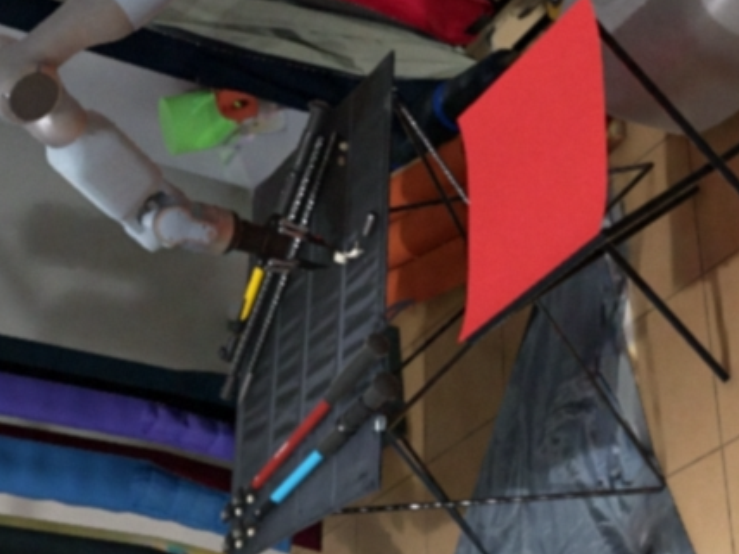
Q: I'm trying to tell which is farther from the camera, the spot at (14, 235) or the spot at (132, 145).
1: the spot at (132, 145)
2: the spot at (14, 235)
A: 2: the spot at (14, 235)
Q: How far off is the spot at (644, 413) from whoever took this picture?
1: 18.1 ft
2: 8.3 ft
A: 2: 8.3 ft
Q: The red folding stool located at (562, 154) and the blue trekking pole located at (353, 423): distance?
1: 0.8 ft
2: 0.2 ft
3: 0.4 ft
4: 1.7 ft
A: 4: 1.7 ft
